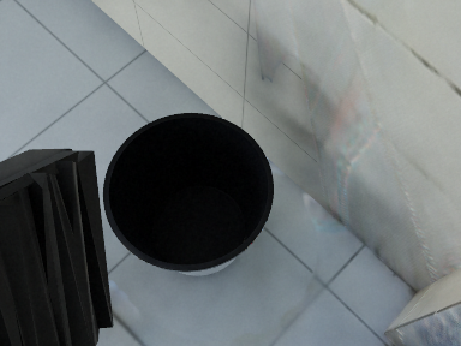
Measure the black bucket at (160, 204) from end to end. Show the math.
True size ≈ 31.1 cm
Edge pixels: (129, 251), (247, 133)
Apparent size = √((247 − 129)² + (251 − 133)²) = 167 px
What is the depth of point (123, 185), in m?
1.10
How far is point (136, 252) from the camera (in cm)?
99.2
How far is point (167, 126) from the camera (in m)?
1.11
